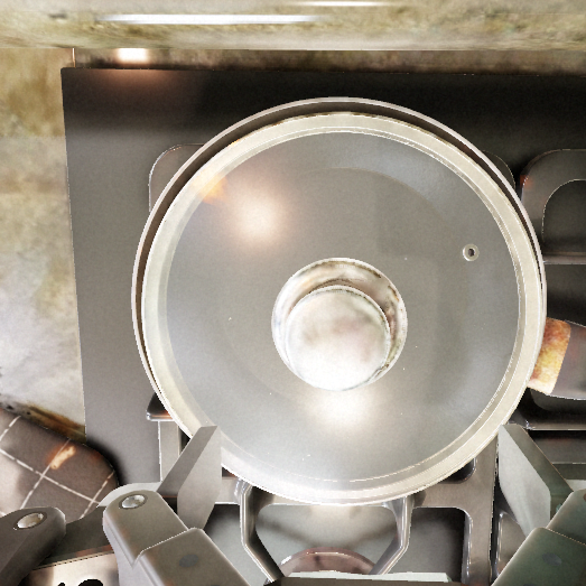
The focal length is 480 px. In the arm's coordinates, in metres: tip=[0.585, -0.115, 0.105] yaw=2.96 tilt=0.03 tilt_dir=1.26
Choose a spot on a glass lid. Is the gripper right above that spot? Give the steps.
Glass lid: at (260, 282)
Where the gripper would land: (357, 377)
Gap right in the image ≈ -0.044 m
Gap up in the image ≈ 0.041 m
Image right, in the arm's axes = (cos(yaw), sin(yaw)) = (cos(2.96), sin(2.96)) = (-0.984, 0.181)
Image up, in the arm's axes = (-sin(yaw), cos(yaw)) = (-0.181, -0.984)
Move = gap right · image right + gap up · image up = -0.044 · (-0.984, 0.181) + 0.041 · (-0.181, -0.984) = (0.036, -0.048) m
Goal = tip + move = (0.585, -0.115) + (0.036, -0.048) = (0.621, -0.163) m
Distance to move = √(0.036² + (-0.048)²) = 0.060 m
Lined up (within 0.02 m)? 0.060 ≥ 0.02, so no
